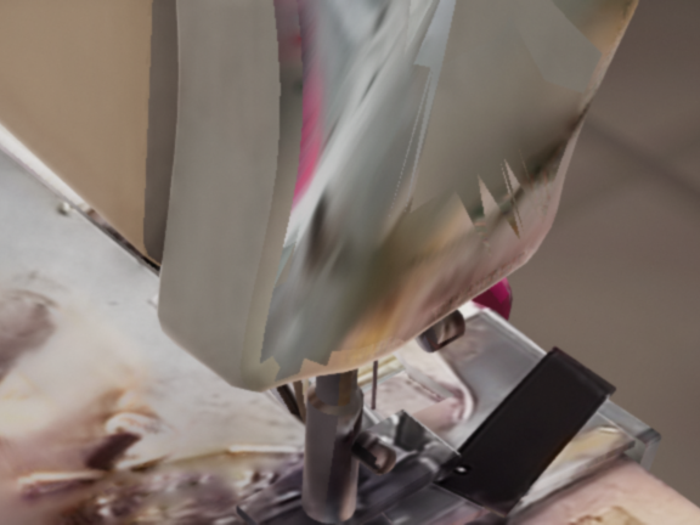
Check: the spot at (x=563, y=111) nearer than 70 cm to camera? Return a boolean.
true
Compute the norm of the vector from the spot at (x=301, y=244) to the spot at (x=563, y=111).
My estimate is 6.0 cm.
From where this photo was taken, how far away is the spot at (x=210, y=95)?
The camera is 34.2 cm from the spot at (x=210, y=95).
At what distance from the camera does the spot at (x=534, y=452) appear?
The camera is 47.5 cm from the spot at (x=534, y=452).
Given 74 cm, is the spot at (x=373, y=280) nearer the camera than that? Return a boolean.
true
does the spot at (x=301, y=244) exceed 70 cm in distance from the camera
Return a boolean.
false
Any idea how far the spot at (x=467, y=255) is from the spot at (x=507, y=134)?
roughly 2.4 cm
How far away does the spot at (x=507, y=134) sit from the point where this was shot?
It's roughly 38.4 cm from the lens.
